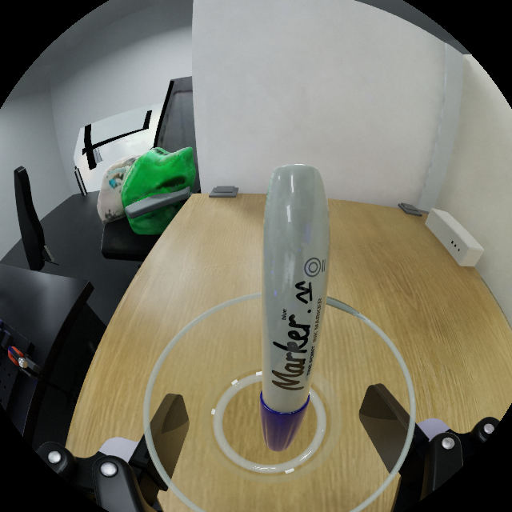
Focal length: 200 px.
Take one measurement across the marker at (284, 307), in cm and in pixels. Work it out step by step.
Actual size ≈ 1.9 cm
Edges: (261, 307), (325, 308)
Size in pixels = √((325 − 261)² + (308 − 307)²) = 64 px
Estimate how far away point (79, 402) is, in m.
0.122
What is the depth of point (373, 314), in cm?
23.1
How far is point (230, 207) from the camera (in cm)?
45.0
